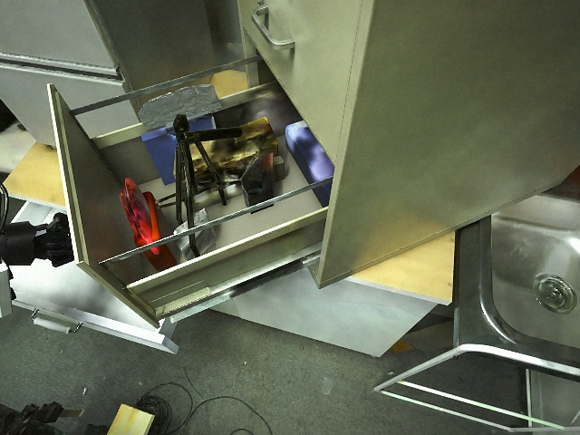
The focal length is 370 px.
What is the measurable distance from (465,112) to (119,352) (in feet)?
5.54

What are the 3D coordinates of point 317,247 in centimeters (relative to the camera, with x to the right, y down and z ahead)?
(5.2, 5.8, 70.3)

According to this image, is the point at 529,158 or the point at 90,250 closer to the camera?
the point at 90,250

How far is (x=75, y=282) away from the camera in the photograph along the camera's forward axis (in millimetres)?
1013

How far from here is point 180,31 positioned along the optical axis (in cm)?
96.5

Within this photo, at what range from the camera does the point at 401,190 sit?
607 millimetres

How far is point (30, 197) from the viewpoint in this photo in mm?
990

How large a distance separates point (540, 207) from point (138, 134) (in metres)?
1.05

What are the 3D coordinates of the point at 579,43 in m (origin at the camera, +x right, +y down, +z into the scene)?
(0.363, -0.219, 0.476)

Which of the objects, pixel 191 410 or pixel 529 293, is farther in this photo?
pixel 191 410

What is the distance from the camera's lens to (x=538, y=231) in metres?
1.10

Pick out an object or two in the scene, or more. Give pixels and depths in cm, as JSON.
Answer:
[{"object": "grey slab", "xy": [168, 111], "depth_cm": 70.6}, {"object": "dark packet", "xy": [255, 190], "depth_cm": 73.9}, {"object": "black tripod stand", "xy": [183, 134], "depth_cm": 59.7}]

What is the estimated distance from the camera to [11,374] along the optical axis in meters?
1.58

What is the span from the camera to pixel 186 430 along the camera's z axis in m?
1.48

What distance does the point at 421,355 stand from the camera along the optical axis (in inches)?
64.33

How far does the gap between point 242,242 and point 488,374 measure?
4.949ft

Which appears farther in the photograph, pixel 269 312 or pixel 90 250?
pixel 269 312

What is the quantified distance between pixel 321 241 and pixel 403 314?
0.48m
